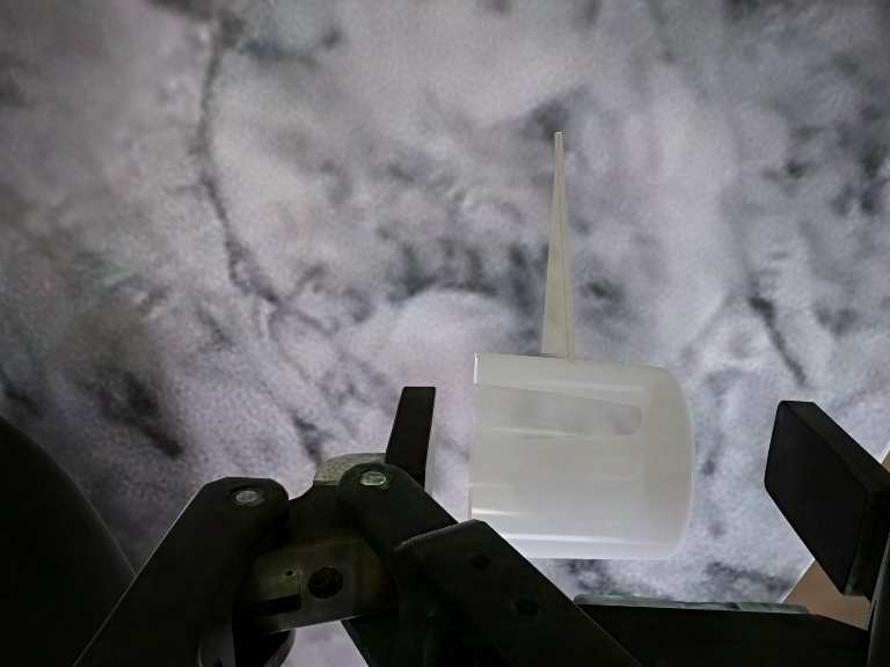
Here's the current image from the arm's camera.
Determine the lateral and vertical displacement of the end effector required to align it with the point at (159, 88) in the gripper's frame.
Left 0.103 m and up 0.071 m
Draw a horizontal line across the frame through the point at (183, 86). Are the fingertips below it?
Yes
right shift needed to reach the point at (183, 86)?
No
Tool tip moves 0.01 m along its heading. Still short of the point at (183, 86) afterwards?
Yes
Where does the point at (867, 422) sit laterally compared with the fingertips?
Right 0.079 m
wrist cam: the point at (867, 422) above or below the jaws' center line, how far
Down 0.014 m
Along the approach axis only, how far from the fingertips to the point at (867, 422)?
0.030 m
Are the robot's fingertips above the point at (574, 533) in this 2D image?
Yes
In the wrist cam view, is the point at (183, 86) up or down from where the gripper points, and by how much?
Up 0.071 m
